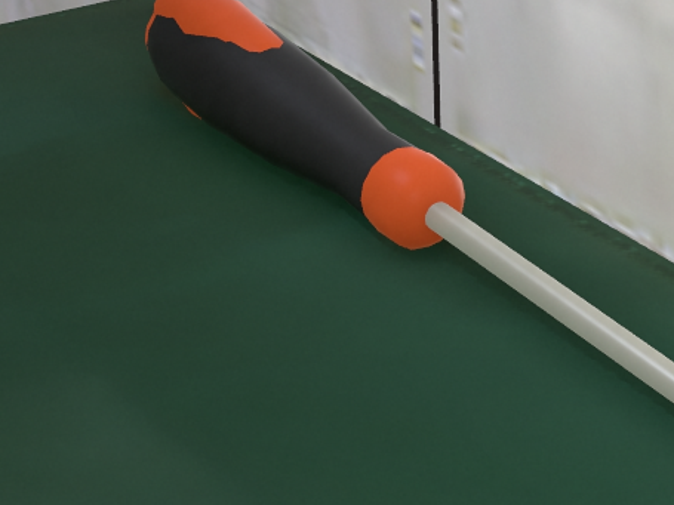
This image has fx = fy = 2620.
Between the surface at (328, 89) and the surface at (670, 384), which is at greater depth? The surface at (328, 89)
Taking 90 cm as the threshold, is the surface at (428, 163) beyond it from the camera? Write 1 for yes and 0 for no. 0
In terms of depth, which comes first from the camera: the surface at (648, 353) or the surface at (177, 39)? The surface at (648, 353)
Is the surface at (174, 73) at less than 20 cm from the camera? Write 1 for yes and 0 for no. 0
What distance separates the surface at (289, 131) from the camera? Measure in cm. 51.9 cm
